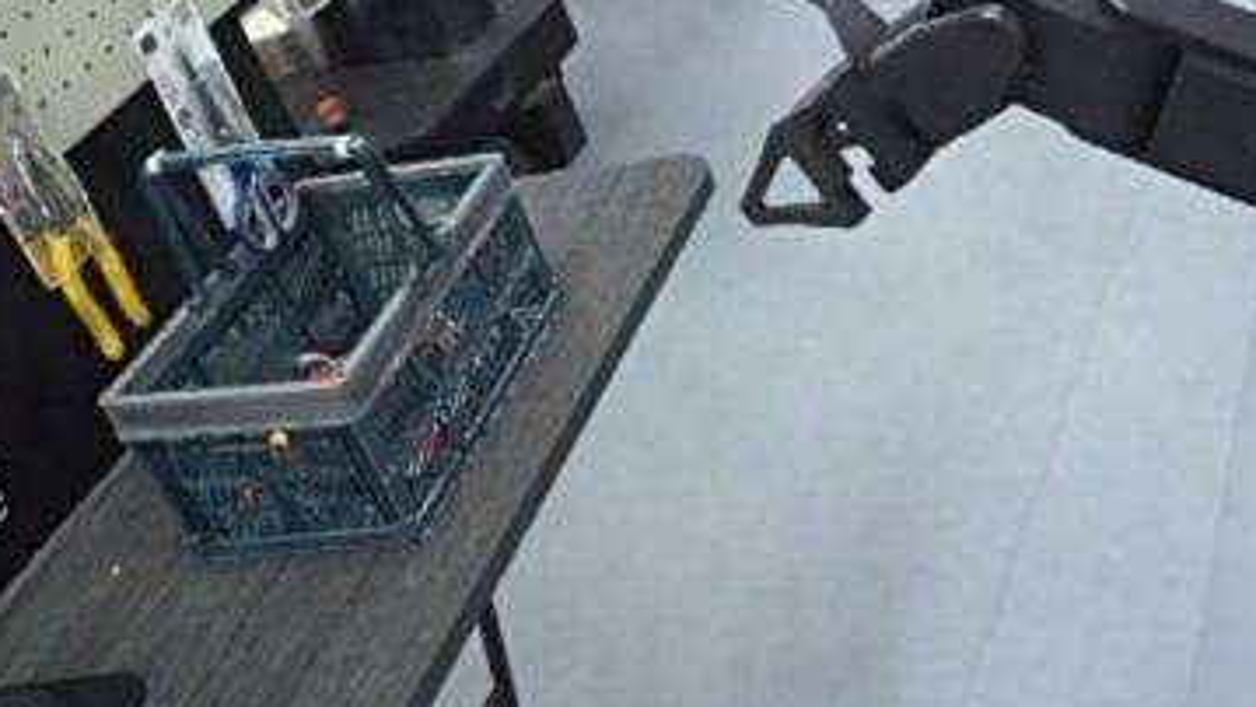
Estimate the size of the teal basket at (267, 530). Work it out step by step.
True span ≈ 31.7 cm
Edges: (133, 361), (551, 324)
Span in the image = √((551 − 133)² + (361 − 324)²) = 420 px
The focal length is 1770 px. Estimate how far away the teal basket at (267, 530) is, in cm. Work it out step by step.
Depth = focal length × true span ÷ span in the image = 1770 × 31.7 ÷ 420 = 133.6 cm
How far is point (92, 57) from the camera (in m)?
1.371
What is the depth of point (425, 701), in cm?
113.2
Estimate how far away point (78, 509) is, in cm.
140.7
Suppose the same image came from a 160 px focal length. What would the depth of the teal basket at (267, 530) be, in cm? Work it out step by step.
Depth = focal length × true span ÷ span in the image = 160 × 31.7 ÷ 420 = 12.1 cm
